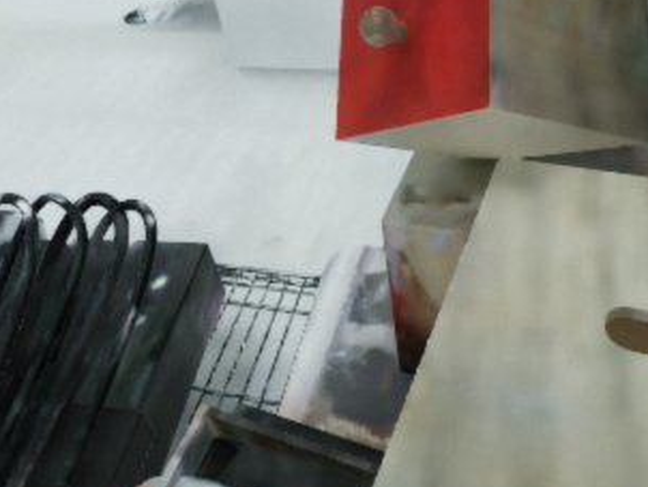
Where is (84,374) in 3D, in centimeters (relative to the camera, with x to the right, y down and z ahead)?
(-19.8, 10.2, 52.3)

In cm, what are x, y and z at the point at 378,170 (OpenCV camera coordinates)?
(9.6, -13.2, 95.9)

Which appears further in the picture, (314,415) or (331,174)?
(331,174)

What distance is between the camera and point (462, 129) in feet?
0.824

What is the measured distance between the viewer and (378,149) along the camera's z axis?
99.8 cm

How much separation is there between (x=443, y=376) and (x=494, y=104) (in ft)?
0.337

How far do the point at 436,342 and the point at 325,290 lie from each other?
293 mm

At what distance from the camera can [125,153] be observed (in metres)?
1.085

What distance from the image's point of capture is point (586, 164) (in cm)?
32.0

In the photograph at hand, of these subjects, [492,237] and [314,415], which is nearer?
[492,237]

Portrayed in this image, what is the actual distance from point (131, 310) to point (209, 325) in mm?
155

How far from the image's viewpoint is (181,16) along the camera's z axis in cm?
148.0

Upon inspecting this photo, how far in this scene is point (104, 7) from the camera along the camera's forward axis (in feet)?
5.171

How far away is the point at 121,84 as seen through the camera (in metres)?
1.263

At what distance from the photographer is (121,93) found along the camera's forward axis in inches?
48.72

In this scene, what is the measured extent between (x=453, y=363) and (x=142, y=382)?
0.400 m
